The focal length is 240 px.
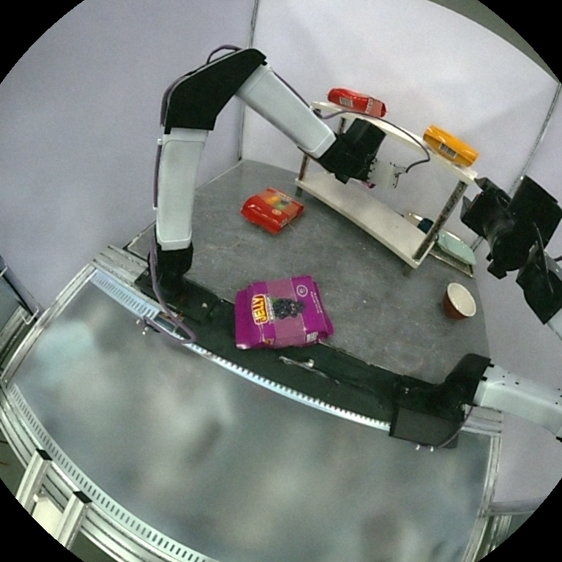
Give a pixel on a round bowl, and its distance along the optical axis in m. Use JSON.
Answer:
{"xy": [453, 308], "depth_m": 0.517}

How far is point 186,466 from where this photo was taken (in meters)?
0.28

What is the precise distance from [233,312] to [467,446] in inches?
25.13

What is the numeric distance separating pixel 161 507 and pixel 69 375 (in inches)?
12.29

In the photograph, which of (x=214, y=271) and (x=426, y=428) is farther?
(x=214, y=271)

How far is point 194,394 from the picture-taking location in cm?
36.7

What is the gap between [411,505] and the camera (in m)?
0.25

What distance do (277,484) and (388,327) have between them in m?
0.41

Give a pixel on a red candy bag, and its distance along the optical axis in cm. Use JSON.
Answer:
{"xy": [279, 207], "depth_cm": 67.0}

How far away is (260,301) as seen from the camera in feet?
1.49

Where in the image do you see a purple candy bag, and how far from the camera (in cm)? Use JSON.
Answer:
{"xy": [306, 321], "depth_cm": 43.2}

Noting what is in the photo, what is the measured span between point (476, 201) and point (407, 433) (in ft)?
1.40

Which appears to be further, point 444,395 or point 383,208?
point 383,208

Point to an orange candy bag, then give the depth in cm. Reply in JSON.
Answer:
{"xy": [456, 151], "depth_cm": 36.7}

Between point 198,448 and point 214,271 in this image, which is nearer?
point 198,448

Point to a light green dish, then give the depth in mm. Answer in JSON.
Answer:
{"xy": [452, 244], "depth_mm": 808}

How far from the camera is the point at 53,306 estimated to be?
0.41m

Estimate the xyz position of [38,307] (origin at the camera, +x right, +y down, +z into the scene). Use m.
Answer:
(-0.637, 0.070, 0.383)

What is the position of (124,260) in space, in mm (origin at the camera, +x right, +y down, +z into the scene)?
(-418, -56, 533)

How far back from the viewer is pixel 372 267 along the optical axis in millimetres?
642

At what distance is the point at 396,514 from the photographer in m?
0.24

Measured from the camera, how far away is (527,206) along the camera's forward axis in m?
0.15
